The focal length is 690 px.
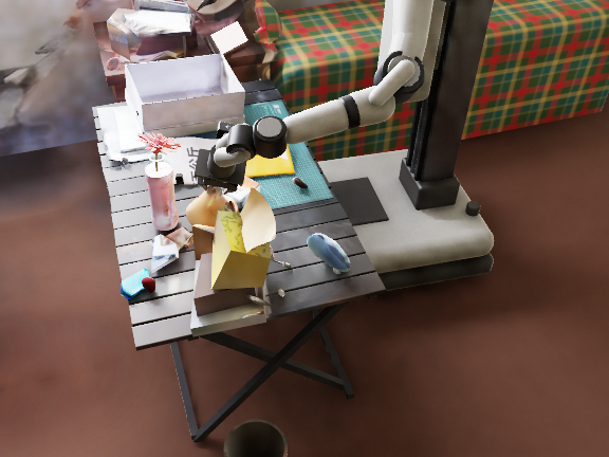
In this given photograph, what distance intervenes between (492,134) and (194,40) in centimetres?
120.8

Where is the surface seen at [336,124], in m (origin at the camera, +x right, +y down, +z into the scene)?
(0.061, -0.197, 1.300)

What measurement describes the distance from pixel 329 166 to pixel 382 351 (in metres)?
0.62

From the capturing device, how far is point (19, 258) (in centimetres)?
212.6

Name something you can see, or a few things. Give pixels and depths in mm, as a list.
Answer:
- white open box [168,106]: 1735 mm
- small white packet [167,252]: 1498 mm
- pink bottle [154,172]: 1456 mm
- grey-brown rectangular block [209,302]: 1341 mm
- yellow package [252,250]: 1313 mm
- flat grey slab [240,315]: 1365 mm

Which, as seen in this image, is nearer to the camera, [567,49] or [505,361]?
[505,361]

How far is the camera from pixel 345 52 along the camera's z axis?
224.2 cm

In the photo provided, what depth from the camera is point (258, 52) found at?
7.168ft

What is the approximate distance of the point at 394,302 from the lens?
2.05 metres

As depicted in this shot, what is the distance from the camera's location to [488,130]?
8.739 ft

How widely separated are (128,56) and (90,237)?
0.59m

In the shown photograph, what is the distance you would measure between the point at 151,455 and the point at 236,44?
1261 mm

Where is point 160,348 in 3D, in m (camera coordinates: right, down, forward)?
(-0.402, 0.335, 1.899)

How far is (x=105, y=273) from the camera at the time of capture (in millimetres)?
2093

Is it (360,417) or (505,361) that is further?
(505,361)

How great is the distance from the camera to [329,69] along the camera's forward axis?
2.22m

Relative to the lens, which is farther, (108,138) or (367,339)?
(367,339)

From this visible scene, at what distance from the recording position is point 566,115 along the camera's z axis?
2755 mm
